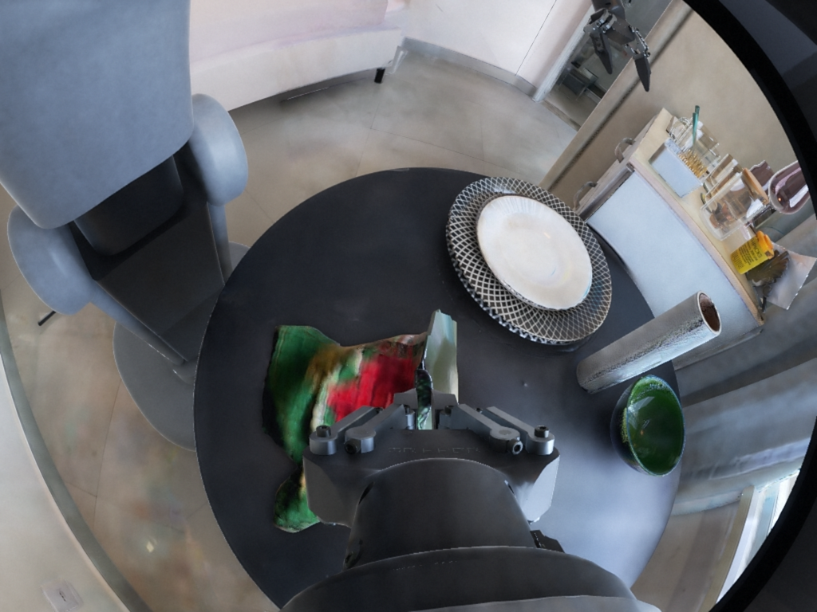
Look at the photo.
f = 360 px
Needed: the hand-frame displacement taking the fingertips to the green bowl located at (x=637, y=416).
It needs 32cm to the right, 11cm down and 18cm forward.
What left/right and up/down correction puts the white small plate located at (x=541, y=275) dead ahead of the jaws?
17cm to the right and 9cm up.
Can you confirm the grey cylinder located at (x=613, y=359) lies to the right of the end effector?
Yep
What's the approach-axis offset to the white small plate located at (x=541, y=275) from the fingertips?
24cm forward.
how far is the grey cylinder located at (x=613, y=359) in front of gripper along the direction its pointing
Roughly 14cm.
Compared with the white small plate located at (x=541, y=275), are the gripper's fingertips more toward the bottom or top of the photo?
The gripper's fingertips are nearer the bottom of the photo than the white small plate located at (x=541, y=275).
